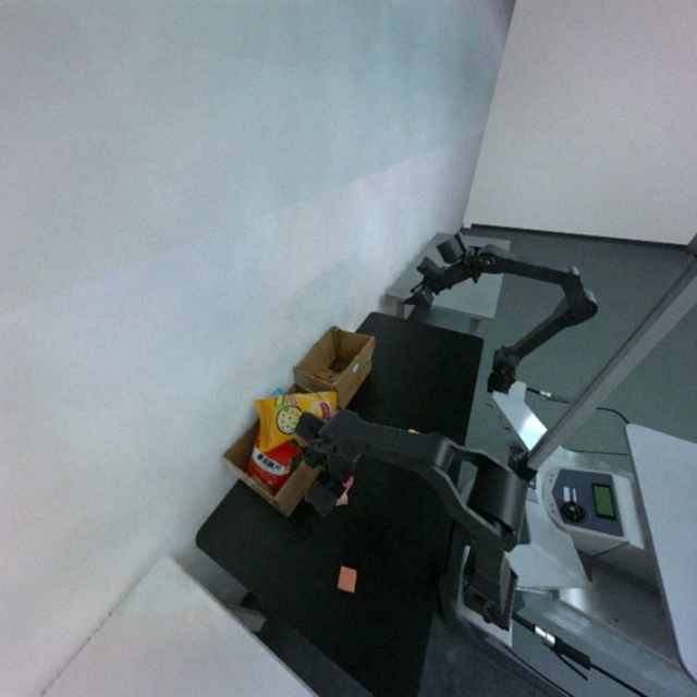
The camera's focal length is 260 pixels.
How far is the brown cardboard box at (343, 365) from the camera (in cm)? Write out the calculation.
Real size: about 25.0 cm
Edges: (313, 345), (364, 379)
Apparent size = sqrt((364 - 313)^2 + (379 - 345)^2) = 61 px
Distance = focal length * real size / apparent size = 260 * 25.0 / 61 = 106.6 cm
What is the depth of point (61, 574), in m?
0.43
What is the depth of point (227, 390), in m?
0.65
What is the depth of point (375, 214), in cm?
115.4
